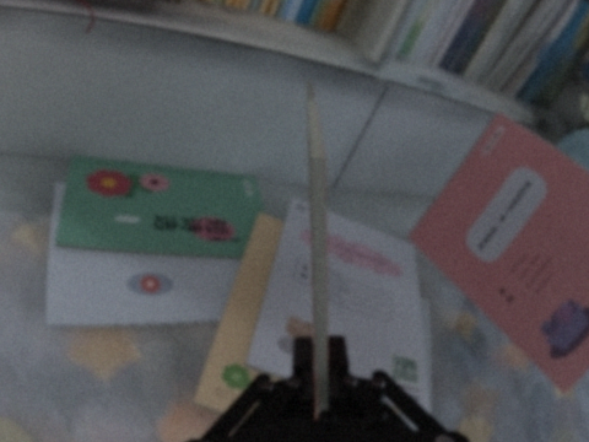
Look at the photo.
Checking: how far is the cabinet at pixel [238, 92] from my camera right now?
Options: 0.195 m | 0.936 m | 0.089 m | 0.427 m
-> 0.427 m
Checking: how far is the green book at pixel [96, 200] from my camera right now?
Options: 0.392 m | 0.156 m | 0.247 m
-> 0.392 m
Checking: how far is the pink book at pixel [560, 313] from my camera right now?
Options: 0.319 m | 0.666 m | 0.153 m | 0.073 m
-> 0.319 m
Checking: how far is pixel [122, 171] from my camera right now?
Options: 0.435 m | 0.924 m
-> 0.435 m
